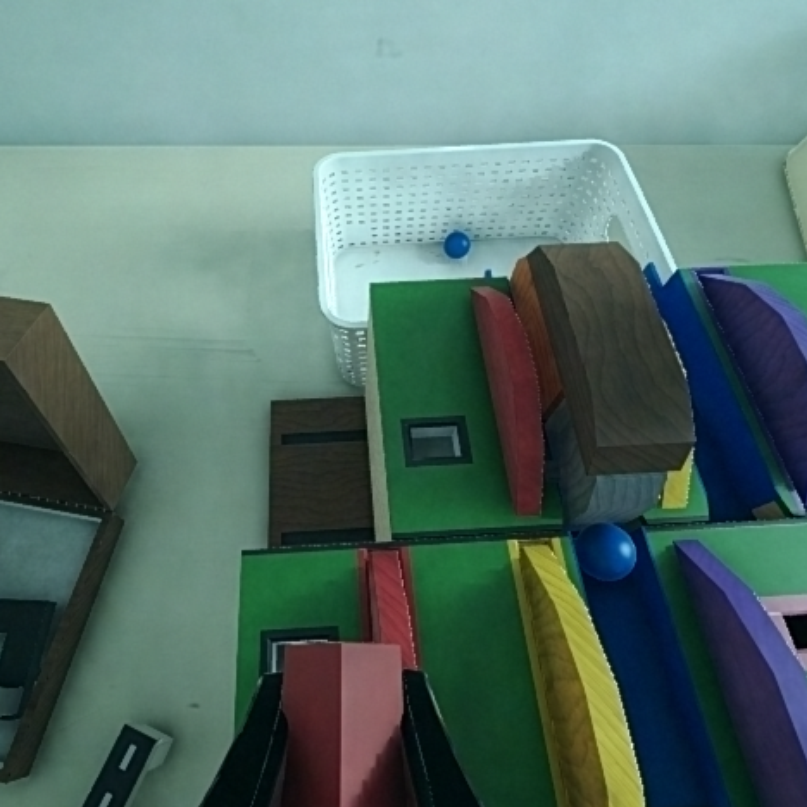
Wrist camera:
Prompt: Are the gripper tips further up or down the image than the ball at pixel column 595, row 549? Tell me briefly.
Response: In the image, the gripper tips appear further down.

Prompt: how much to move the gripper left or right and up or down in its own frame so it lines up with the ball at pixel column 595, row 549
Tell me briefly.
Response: You'd move 9.4 cm right and 2.1 cm down.

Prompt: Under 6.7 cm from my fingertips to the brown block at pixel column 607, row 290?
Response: No

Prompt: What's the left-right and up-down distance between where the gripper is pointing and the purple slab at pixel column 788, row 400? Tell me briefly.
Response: Translate 18.0 cm right and 2.5 cm up.

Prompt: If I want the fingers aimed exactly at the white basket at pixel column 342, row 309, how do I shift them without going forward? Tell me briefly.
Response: 0.6 cm left and 1.5 cm up should do it.

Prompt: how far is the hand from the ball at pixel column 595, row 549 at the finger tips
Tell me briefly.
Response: It's 12.5 cm.

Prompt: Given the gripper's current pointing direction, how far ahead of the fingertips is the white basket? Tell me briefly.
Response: About 32.1 cm along the axis.

